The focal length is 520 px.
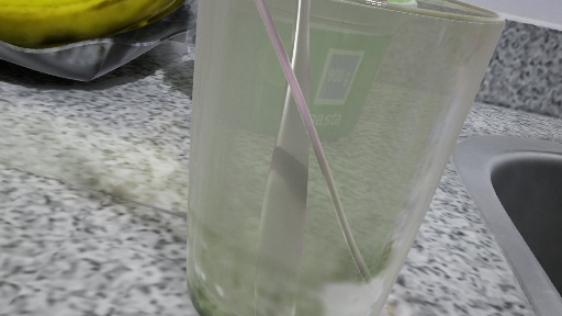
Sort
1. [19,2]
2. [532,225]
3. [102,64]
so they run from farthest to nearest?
[532,225]
[19,2]
[102,64]

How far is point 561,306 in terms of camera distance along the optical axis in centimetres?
21.2

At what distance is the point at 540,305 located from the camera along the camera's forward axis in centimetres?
21.0

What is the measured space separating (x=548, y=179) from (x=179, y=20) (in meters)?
0.35

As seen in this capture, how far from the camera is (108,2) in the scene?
0.36 meters

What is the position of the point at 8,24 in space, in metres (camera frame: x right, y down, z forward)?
(-0.185, -0.090, 0.356)

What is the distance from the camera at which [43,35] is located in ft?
1.19

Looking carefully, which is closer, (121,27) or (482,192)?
(482,192)

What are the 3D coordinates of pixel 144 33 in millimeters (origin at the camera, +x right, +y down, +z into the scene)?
(-126, -115, 486)

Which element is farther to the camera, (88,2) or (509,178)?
(509,178)

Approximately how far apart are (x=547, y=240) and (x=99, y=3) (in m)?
0.39

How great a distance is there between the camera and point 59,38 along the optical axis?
0.37m

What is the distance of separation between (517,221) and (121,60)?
326mm

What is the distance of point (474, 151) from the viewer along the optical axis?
0.37 m

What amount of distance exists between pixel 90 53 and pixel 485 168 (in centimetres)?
26.2

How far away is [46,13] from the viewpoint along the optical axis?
0.36 metres

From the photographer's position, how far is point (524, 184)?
408 millimetres

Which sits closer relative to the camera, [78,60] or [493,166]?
[78,60]

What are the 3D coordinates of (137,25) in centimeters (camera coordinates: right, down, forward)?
(-11.5, -10.6, 42.1)

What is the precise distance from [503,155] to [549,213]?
3.28 inches

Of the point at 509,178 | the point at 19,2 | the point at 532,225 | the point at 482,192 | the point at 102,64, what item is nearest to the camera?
the point at 482,192

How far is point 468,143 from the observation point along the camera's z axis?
0.39m

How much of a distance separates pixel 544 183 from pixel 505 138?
0.05 meters
